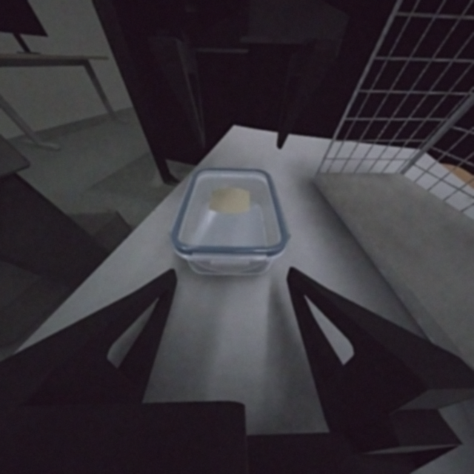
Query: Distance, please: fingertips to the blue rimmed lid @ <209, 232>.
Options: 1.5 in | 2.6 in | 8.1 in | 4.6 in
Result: 1.5 in
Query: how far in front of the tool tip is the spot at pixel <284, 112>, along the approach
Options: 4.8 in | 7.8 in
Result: 4.8 in
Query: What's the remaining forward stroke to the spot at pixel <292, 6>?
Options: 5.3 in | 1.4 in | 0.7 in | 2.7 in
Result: 2.7 in
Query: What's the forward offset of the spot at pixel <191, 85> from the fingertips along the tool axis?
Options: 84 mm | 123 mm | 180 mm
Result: 123 mm
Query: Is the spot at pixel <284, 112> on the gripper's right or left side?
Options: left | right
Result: right
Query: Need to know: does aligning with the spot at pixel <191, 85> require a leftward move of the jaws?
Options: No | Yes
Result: Yes
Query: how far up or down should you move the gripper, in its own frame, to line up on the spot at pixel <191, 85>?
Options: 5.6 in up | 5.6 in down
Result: 5.6 in up
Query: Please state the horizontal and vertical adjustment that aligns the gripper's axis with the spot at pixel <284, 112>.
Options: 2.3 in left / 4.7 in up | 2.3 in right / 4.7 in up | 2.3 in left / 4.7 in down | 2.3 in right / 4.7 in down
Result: 2.3 in right / 4.7 in up
